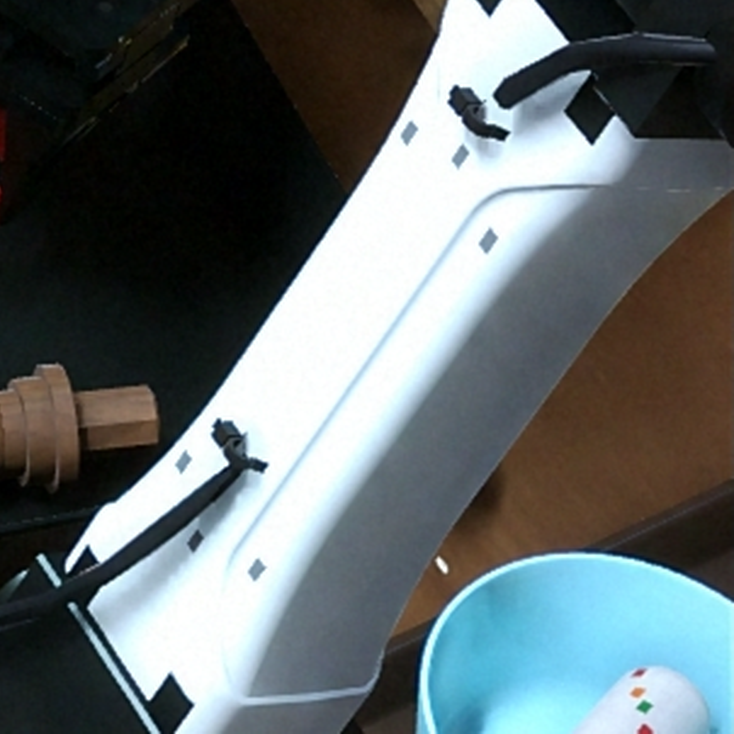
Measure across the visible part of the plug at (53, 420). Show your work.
Real size: about 3.7 cm
Edges: (53, 364), (53, 493)
Size in the image = 493 - 364 = 129 px
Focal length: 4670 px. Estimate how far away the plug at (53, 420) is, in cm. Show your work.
Depth = focal length * real size / size in the image = 4670 * 3.7 / 129 = 133.9 cm
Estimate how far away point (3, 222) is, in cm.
137.0
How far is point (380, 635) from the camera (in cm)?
106.6
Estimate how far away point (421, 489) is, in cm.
103.1
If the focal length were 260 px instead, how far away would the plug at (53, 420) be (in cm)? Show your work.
Depth = focal length * real size / size in the image = 260 * 3.7 / 129 = 7.5 cm
